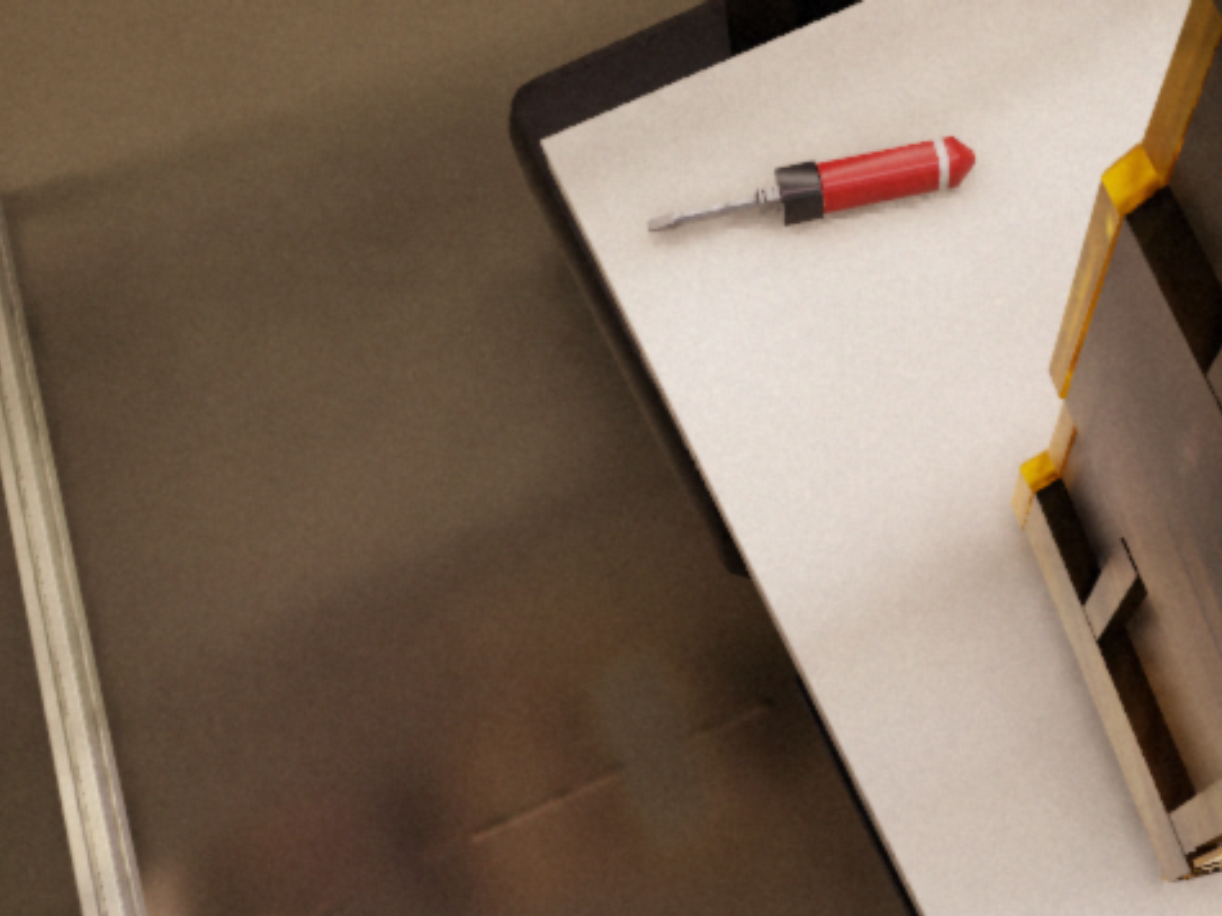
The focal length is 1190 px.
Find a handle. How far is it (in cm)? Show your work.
Location: (937, 165)
Endpoints: (822, 187), (974, 157)
Size in pixels = √((974 − 822)² + (187 − 157)²) = 155 px
Real size ≈ 6.9 cm
Distance = focal length × real size / size in pixels = 1190 × 6.9 / 155 = 53.0 cm
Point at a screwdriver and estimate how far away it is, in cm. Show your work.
Location: (793, 191)
Endpoints: (648, 226), (822, 188)
Size in pixels = √((822 − 648)² + (226 − 188)²) = 178 px
Real size ≈ 8.0 cm
Distance = focal length × real size / size in pixels = 1190 × 8.0 / 178 = 53.5 cm
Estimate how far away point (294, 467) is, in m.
1.29
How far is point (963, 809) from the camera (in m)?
0.42
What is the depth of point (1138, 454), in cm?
30.3
